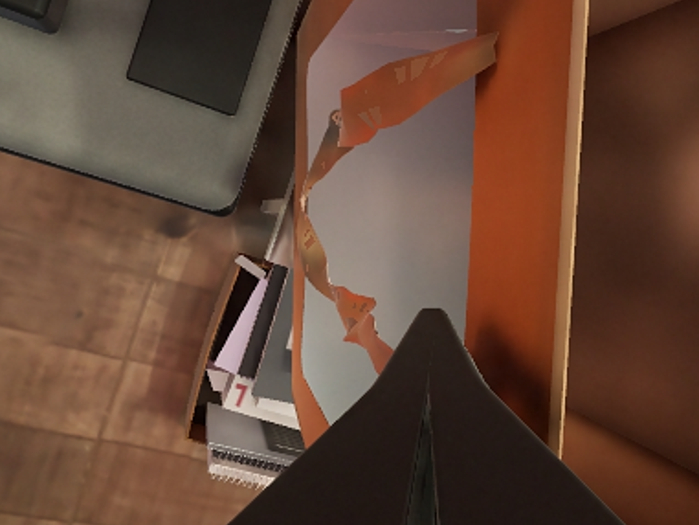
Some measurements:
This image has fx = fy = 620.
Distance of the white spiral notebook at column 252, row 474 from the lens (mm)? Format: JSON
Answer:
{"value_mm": 881}
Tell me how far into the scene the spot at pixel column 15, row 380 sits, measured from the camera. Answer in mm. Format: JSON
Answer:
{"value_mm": 1065}
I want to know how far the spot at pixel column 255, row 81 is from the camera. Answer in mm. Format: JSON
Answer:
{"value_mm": 914}
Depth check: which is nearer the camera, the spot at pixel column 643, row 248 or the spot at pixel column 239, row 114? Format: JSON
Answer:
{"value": "spot at pixel column 643, row 248"}
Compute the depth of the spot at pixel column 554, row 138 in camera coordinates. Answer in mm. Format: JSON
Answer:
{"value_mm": 88}
